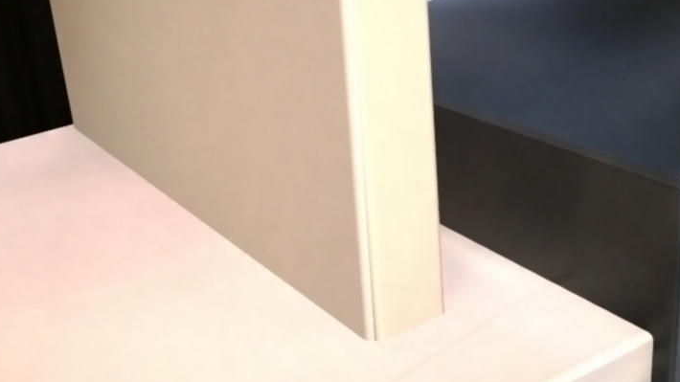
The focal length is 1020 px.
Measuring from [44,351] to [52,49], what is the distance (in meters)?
0.877

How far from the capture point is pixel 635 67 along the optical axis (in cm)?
12.1

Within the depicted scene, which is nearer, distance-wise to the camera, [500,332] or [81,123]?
[500,332]

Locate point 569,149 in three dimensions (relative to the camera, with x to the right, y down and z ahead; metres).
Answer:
(0.027, -0.005, 0.117)

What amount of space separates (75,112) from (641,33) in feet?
0.358

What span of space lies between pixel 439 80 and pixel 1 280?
66 mm

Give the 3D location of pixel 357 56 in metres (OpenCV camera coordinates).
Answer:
(0.002, -0.014, 0.103)

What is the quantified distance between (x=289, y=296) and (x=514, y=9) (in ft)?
0.173

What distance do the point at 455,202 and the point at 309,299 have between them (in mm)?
26

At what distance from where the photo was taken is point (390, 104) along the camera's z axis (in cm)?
10.7

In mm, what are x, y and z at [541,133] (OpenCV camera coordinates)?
(24, -7, 121)

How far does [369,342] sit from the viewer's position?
4.63 inches

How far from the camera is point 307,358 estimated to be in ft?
0.379

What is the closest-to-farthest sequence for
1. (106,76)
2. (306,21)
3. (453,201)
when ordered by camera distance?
(306,21), (453,201), (106,76)

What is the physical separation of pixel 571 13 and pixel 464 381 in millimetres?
55

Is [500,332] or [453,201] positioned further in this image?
[453,201]

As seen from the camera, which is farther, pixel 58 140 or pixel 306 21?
pixel 58 140

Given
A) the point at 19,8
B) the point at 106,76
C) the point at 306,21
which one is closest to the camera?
the point at 306,21

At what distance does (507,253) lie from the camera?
0.132 metres

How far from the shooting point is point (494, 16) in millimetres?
145

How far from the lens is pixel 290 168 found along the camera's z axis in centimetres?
12.1

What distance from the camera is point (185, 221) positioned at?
0.152 metres

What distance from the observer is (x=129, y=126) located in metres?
0.167
